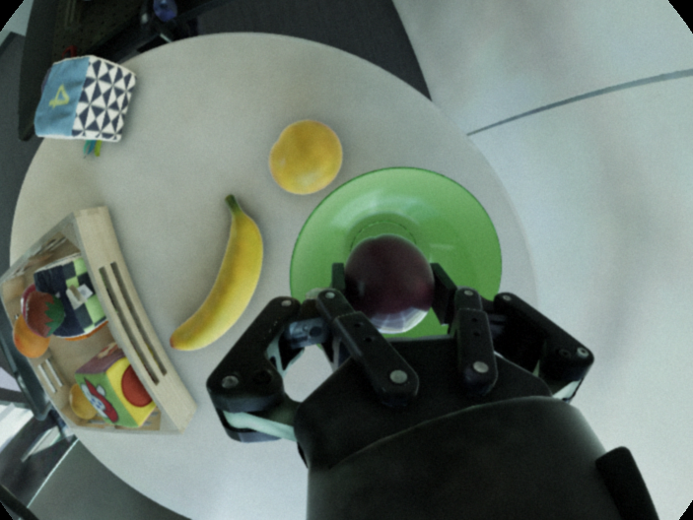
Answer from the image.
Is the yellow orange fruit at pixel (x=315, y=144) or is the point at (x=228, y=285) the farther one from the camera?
point at (x=228, y=285)
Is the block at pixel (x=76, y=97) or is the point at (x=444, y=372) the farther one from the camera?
block at pixel (x=76, y=97)
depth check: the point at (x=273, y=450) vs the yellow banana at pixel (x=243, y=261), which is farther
point at (x=273, y=450)
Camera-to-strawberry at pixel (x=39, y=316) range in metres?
0.155
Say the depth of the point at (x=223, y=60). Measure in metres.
0.221
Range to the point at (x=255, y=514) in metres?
0.394
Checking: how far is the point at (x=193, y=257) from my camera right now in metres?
0.268
